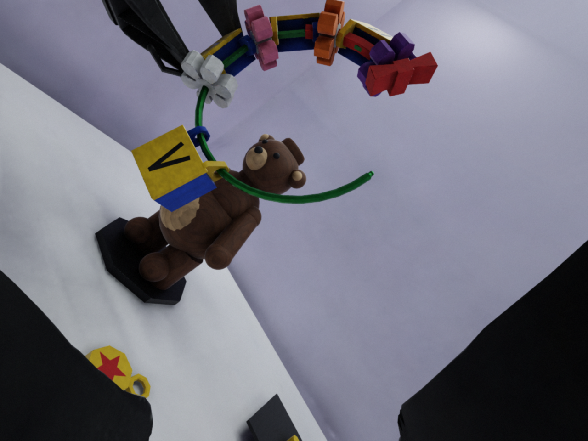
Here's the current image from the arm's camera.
### The lei seen at (219, 60) — depth?
About 200 millimeters.

### From this vantage point, how far off is pixel (97, 273)?
About 265 millimeters.

### Give the depth of pixel (328, 349) relative to the camera.
About 542 millimeters.

### What's the distance between the lei seen at (219, 60) and pixel (219, 232)?
About 171 millimeters.

### Pixel (219, 232) closer than 450 millimeters to the lens?
Yes.

### Judge whether pixel (302, 160) lies more than 200 millimeters away from the camera.
Yes.

### Okay, pixel (37, 19) versus pixel (158, 412): which one's closer to the camera?
Pixel (158, 412).

### What's the 3D distance pixel (302, 160) to pixel (1, 201)?
About 287 millimeters.

